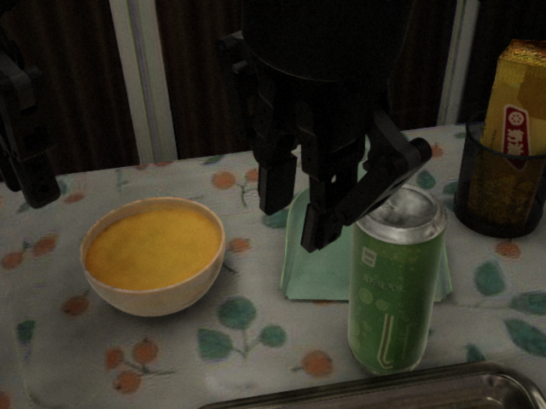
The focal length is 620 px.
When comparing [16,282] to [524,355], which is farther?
[16,282]

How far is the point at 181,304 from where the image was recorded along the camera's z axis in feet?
1.568

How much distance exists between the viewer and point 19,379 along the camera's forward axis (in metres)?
0.465

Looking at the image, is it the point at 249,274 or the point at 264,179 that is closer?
the point at 264,179

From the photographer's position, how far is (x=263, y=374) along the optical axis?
461 mm

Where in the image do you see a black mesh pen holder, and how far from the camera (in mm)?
[490, 177], 533 mm

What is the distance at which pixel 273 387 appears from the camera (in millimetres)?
452

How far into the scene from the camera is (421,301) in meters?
0.403

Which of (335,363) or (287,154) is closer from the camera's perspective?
(287,154)

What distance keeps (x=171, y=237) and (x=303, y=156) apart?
0.794ft

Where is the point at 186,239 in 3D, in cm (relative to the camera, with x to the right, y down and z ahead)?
(-7.3, 2.9, 51.8)

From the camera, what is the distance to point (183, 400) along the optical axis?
1.461ft

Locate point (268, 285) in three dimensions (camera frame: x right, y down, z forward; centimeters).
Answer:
(-0.4, 7.0, 53.2)

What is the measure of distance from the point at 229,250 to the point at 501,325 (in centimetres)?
24.0

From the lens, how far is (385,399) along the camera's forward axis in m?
0.427

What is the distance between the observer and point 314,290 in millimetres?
519

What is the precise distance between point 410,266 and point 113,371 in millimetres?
242

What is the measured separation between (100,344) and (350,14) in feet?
1.160
